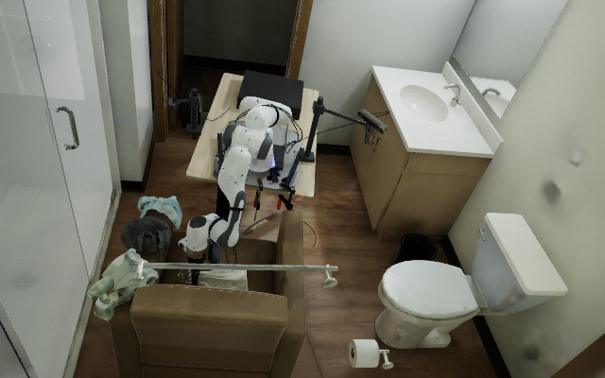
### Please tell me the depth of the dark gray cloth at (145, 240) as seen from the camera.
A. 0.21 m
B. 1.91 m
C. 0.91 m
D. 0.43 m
B

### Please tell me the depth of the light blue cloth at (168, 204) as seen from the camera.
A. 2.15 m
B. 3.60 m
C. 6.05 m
A

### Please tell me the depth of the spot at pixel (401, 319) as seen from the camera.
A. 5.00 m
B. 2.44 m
B

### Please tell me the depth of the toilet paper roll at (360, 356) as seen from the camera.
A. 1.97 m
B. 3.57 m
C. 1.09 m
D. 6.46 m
A

